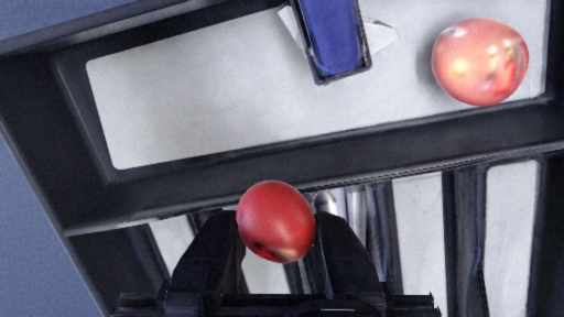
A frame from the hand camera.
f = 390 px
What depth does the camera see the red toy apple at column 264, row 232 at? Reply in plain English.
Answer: Roughly 5.5 in.
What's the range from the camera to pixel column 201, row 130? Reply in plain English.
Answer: It's 9.4 in away.
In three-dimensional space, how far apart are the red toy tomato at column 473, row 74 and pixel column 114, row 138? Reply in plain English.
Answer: 8.1 in
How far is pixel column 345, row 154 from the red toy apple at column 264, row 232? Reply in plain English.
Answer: Close to 3.8 in.
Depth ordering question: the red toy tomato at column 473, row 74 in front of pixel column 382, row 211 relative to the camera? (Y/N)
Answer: Y
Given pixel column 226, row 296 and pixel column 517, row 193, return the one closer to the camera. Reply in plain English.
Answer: It's pixel column 226, row 296.
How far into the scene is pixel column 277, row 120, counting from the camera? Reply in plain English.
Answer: Approximately 9.2 in.
